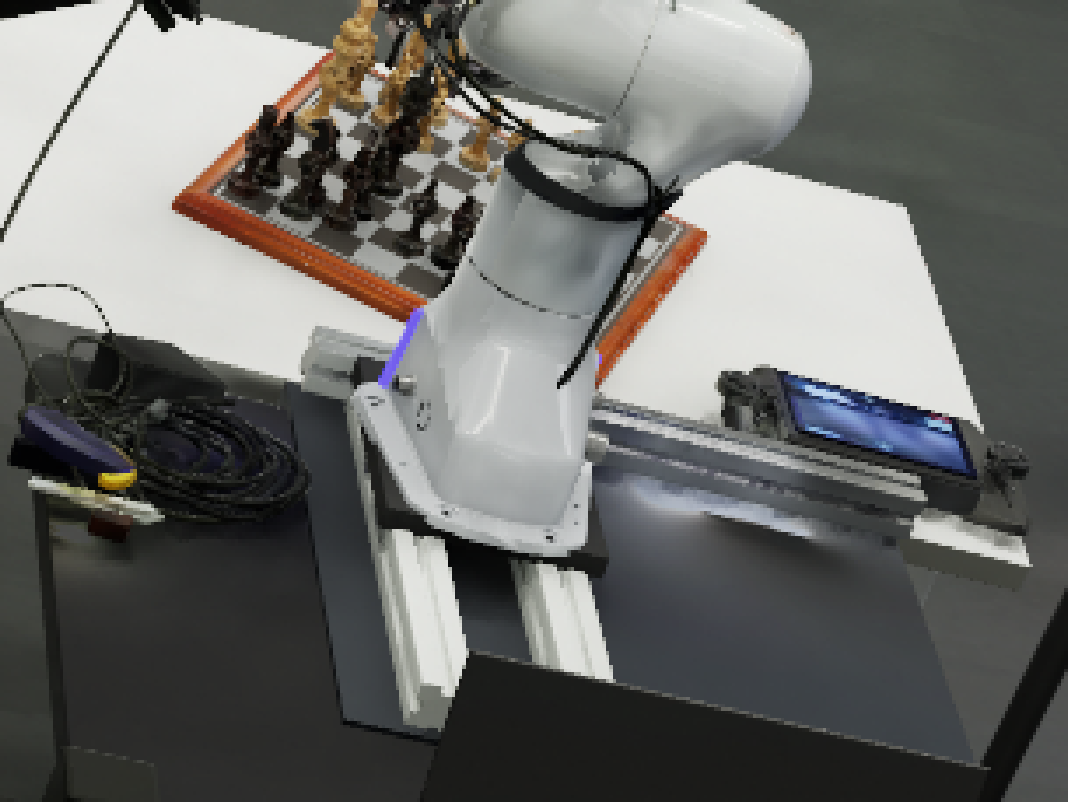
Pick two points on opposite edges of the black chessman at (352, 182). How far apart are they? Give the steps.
Actual size: about 8.7 cm
Edges: (336, 231), (369, 133)
Size in the image = sqrt((369 - 336)^2 + (231 - 133)^2) = 103 px
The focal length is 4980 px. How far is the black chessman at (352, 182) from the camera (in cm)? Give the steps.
Depth = focal length * actual size / size in the image = 4980 * 8.7 / 103 = 420.6 cm
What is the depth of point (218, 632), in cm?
341.0
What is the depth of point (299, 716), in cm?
335.6
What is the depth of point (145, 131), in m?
4.125
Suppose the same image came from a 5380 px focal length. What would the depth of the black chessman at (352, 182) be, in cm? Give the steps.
Depth = focal length * actual size / size in the image = 5380 * 8.7 / 103 = 454.4 cm
